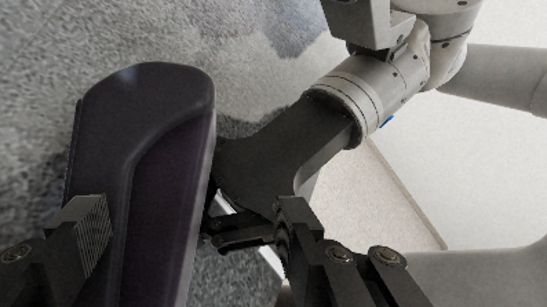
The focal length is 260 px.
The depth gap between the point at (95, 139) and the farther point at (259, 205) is seven centimetres.
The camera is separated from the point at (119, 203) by nine centimetres.
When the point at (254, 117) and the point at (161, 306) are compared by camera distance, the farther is the point at (254, 117).
